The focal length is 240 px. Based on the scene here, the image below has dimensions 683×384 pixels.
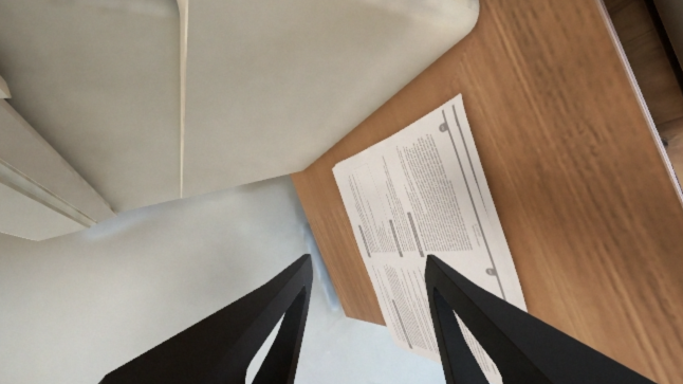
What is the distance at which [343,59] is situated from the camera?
0.166 m

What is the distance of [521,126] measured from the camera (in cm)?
17.5

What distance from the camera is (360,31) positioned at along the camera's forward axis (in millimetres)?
145

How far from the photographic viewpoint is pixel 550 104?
0.523ft

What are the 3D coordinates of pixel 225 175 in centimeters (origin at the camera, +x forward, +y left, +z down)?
(31.4, 14.0, -2.0)

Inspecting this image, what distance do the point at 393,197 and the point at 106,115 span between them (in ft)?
0.810

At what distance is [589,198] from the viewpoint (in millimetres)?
153

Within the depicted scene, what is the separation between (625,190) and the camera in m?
0.139

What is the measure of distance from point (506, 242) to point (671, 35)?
612mm

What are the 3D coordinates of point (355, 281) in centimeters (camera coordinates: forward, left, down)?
(41.3, -2.9, 15.8)

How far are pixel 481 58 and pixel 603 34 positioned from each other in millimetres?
68

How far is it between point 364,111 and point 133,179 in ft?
0.772

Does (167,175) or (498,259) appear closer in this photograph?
(498,259)

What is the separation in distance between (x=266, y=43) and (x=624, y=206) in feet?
0.770

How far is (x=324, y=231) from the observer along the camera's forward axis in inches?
17.87

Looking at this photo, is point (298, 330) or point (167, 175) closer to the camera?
point (298, 330)

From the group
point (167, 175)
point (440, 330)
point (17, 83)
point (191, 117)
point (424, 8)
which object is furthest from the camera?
point (167, 175)

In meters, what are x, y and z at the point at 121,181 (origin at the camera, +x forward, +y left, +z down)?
(0.237, 0.198, -0.008)

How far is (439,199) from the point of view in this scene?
0.240 m

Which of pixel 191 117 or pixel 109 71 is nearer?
pixel 109 71

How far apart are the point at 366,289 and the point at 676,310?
12.67 inches

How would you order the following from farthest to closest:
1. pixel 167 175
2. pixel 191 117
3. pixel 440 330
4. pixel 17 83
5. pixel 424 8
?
1. pixel 167 175
2. pixel 191 117
3. pixel 424 8
4. pixel 17 83
5. pixel 440 330

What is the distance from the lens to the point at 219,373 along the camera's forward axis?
47 millimetres
